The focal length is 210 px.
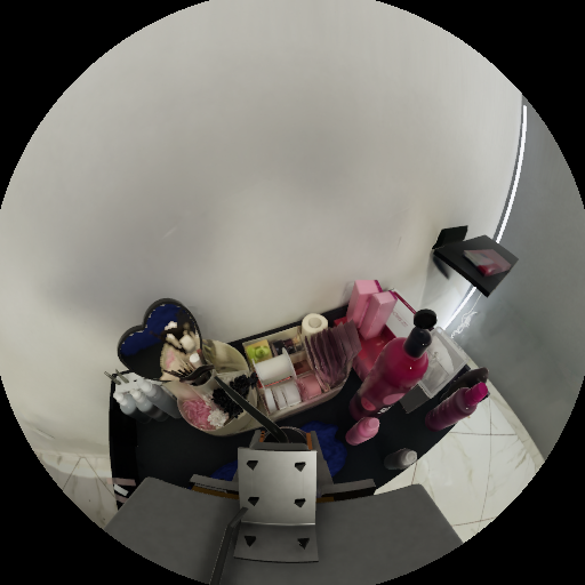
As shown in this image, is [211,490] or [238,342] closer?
[211,490]

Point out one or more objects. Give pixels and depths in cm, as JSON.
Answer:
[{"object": "purple bottle", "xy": [443, 416], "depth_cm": 25.1}, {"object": "tall pink box", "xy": [359, 309], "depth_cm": 39.3}, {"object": "large pink bottle", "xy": [395, 374], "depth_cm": 20.3}, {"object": "translucent bottle", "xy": [163, 400], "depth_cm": 27.5}]

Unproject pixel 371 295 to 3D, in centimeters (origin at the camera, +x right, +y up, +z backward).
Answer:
(14.6, -0.5, -36.7)

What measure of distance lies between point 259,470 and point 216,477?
316mm

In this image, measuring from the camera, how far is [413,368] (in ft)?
0.644

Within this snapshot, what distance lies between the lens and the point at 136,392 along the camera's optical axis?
0.849 feet

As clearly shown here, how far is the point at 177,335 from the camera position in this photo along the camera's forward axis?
24.5 centimetres

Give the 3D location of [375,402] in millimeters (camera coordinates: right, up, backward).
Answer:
(119, -158, -255)

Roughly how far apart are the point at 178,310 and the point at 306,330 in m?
0.225

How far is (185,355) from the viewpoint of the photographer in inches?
10.97

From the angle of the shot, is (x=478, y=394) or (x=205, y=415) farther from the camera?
(x=205, y=415)

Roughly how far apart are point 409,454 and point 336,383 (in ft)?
0.648

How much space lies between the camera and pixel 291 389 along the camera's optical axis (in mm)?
322

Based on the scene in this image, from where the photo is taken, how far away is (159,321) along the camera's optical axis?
212 mm

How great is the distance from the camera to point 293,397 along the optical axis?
0.314 metres

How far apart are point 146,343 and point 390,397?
1.046 feet

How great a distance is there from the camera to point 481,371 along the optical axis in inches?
9.45

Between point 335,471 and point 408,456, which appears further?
point 335,471
